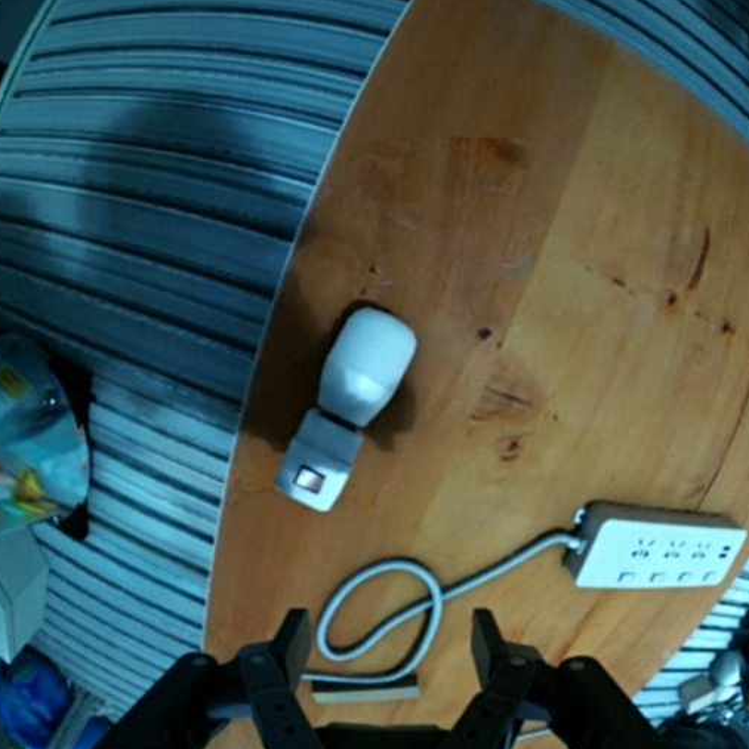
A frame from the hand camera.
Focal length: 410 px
Q: whats the distance to the point at (120, 393) from the gripper fingers
Report lengths in m.
A: 0.291
Q: whats the distance to the white power strip near (619, 557) from the gripper fingers
Report lengths in m.
A: 0.249
Q: whats the distance to the white bulb holder near (321, 481) from the gripper fingers
Report lengths in m.
A: 0.101
